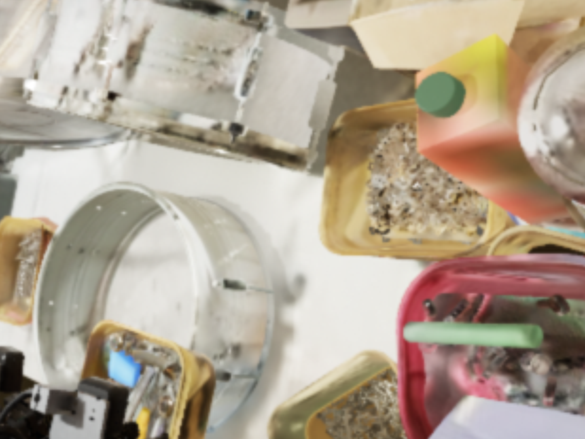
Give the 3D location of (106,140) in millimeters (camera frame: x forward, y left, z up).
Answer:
(1268, 313, 133)

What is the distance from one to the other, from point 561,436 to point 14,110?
894mm

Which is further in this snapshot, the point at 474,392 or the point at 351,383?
the point at 351,383

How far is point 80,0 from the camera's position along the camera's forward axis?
31.01 inches

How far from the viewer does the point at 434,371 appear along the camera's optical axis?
498 mm

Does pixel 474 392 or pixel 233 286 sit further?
pixel 233 286

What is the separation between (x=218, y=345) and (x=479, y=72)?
1.697 ft

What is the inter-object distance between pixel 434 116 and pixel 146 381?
435 millimetres

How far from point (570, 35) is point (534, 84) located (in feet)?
0.105

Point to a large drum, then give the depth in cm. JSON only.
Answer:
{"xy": [231, 70], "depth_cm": 76.5}

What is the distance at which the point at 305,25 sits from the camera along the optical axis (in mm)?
738

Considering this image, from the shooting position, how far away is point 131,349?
33.10 inches

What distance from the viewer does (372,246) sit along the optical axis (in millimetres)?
858

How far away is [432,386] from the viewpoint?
496mm

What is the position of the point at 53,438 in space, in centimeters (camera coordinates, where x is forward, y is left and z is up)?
(62.8, 19.9, -18.4)

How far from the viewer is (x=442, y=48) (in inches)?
24.04

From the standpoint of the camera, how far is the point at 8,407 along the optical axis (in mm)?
666

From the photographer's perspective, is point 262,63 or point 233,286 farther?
point 233,286
